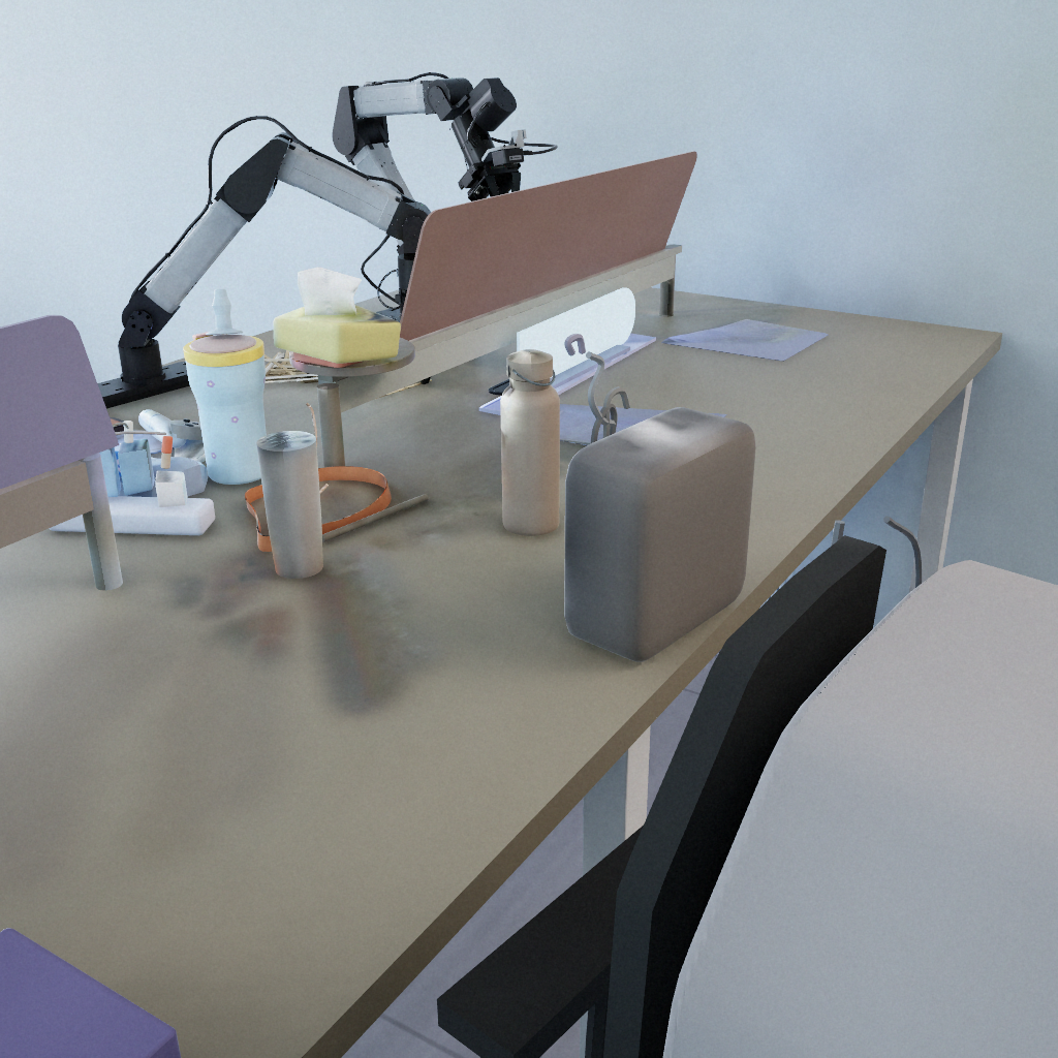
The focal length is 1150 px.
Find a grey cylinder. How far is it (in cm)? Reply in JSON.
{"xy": [278, 459], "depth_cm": 118.9}
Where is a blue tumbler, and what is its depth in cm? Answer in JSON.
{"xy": [231, 392], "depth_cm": 143.6}
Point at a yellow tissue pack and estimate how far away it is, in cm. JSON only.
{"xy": [333, 338], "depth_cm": 139.1}
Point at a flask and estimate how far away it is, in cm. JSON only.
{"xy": [525, 508], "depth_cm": 133.2}
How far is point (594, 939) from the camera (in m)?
0.83
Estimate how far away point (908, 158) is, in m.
2.13
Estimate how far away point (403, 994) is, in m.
1.67
